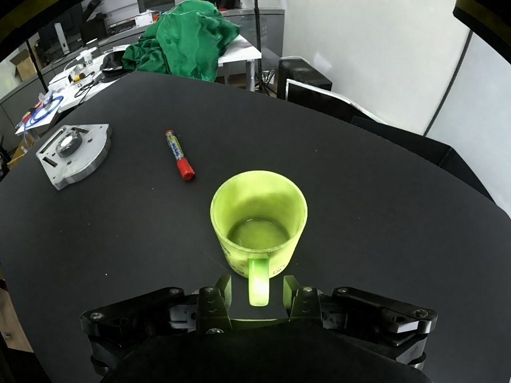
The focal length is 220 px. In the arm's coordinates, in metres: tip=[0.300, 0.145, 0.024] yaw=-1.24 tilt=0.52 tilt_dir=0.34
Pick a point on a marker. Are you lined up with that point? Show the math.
Marker: pixel (171, 137)
Going straight down, the gripper lands at: (257, 292)
Offset right in the picture ≈ -0.153 m
Offset up in the picture ≈ 0.267 m
Picture right, in the arm's axes = (cos(yaw), sin(yaw)) = (cos(-1.24), sin(-1.24)) = (0.325, -0.946)
Picture up, in the arm's axes = (-sin(yaw), cos(yaw)) = (0.946, 0.325)
Move = offset right × picture right + offset up × picture up = -0.153 × (0.325, -0.946) + 0.267 × (0.946, 0.325) = (0.203, 0.232) m
Goal = tip + move = (0.300, 0.145) + (0.203, 0.232) = (0.503, 0.377) m
Distance to move = √(0.203² + 0.232²) = 0.308 m
Lined up (within 0.02 m)? 0.308 ≥ 0.02, so no
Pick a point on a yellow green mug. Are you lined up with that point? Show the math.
Yellow green mug: pixel (257, 207)
Going straight down, the gripper lands at: (257, 292)
Offset right in the picture ≈ 0.001 m
Offset up in the picture ≈ 0.110 m
Picture right, in the arm's axes = (cos(yaw), sin(yaw)) = (cos(-1.24), sin(-1.24)) = (0.325, -0.946)
Picture up, in the arm's axes = (-sin(yaw), cos(yaw)) = (0.946, 0.325)
Move = offset right × picture right + offset up × picture up = 0.001 × (0.325, -0.946) + 0.110 × (0.946, 0.325) = (0.104, 0.035) m
Goal = tip + move = (0.300, 0.145) + (0.104, 0.035) = (0.404, 0.180) m
Distance to move = √(0.104² + 0.035²) = 0.110 m
Lined up (within 0.02 m)? 0.110 ≥ 0.02, so no
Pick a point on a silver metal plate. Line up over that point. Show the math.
Silver metal plate: pixel (88, 149)
Going straight down, the gripper lands at: (257, 292)
Offset right in the picture ≈ -0.353 m
Offset up in the picture ≈ 0.256 m
Picture right, in the arm's axes = (cos(yaw), sin(yaw)) = (cos(-1.24), sin(-1.24)) = (0.325, -0.946)
Picture up, in the arm's axes = (-sin(yaw), cos(yaw)) = (0.946, 0.325)
Move = offset right × picture right + offset up × picture up = -0.353 × (0.325, -0.946) + 0.256 × (0.946, 0.325) = (0.127, 0.417) m
Goal = tip + move = (0.300, 0.145) + (0.127, 0.417) = (0.427, 0.562) m
Distance to move = √(0.127² + 0.417²) = 0.436 m
Lined up before the move (within 0.02 m)? 0.436 ≥ 0.02, so no
